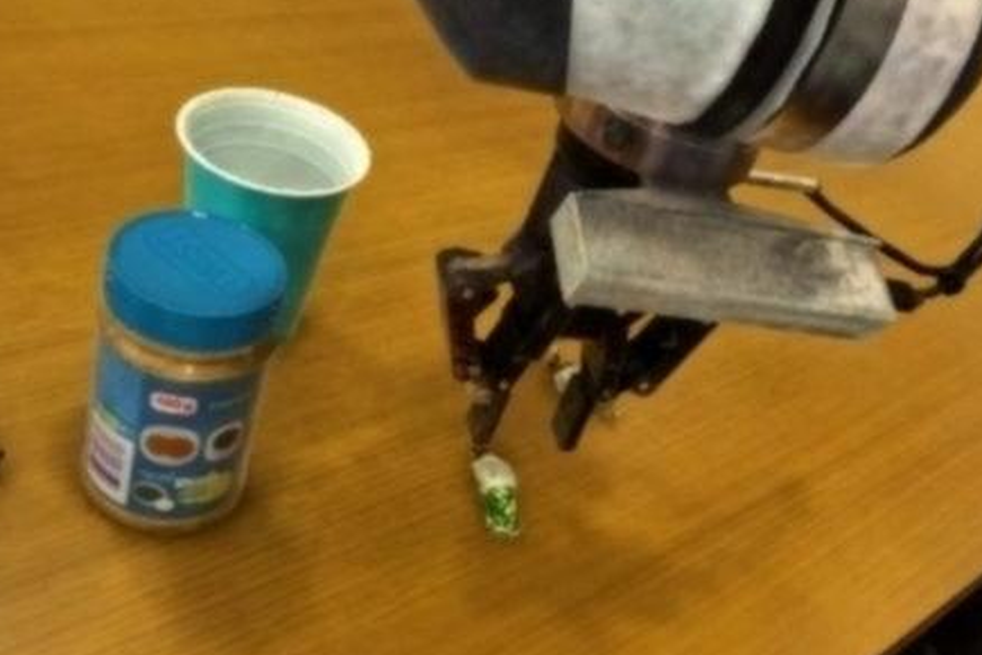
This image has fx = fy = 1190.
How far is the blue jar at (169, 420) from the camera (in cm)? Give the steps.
Real span ~ 7.0 cm
Opposite edges: (90, 406), (252, 435)
Apparent span = sqrt((252 - 90)**2 + (435 - 406)**2) = 165 px
Distance from the camera = focal length * real span / apparent span = 1190 * 7.0 / 165 = 50.5 cm
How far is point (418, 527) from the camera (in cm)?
59.7
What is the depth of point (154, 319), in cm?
46.5
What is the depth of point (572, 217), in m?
0.422
